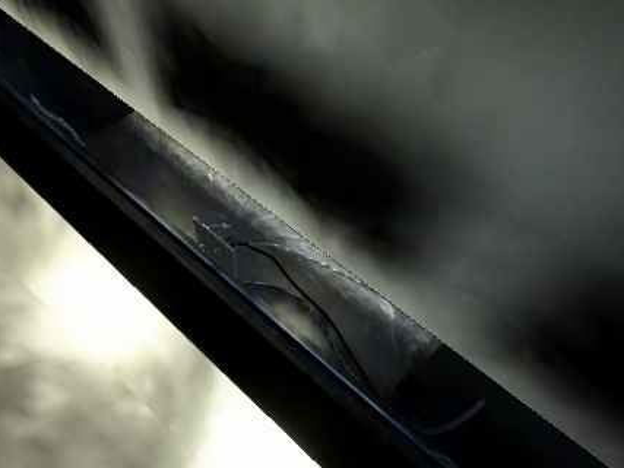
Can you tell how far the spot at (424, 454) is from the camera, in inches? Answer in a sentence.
I'd estimate 32 inches.
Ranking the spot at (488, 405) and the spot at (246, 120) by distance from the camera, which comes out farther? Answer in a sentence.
The spot at (488, 405) is farther.
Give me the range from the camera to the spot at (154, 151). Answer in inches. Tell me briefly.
Maybe 49 inches.
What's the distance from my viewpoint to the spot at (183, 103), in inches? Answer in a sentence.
It's 22 inches away.
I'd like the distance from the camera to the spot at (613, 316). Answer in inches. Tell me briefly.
Maybe 13 inches.
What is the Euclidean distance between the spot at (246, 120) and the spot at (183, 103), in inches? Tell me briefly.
Approximately 5 inches.
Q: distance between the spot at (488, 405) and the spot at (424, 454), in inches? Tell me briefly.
approx 9 inches
